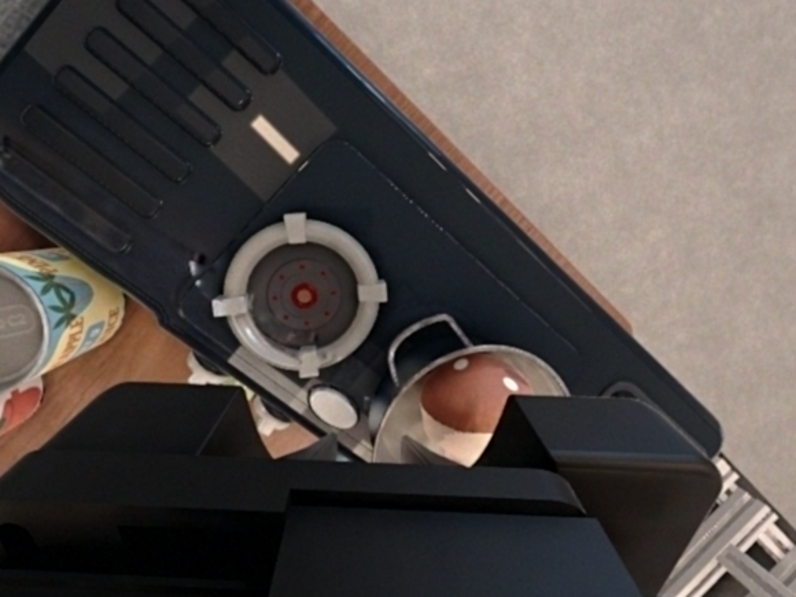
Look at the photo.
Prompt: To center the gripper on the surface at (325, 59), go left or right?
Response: Left

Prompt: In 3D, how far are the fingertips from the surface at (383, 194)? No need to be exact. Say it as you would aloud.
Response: Twelve centimetres

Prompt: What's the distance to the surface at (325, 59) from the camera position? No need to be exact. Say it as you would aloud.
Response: Sixteen centimetres

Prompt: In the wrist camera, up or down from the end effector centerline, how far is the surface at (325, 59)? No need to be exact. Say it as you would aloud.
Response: Sixteen centimetres up

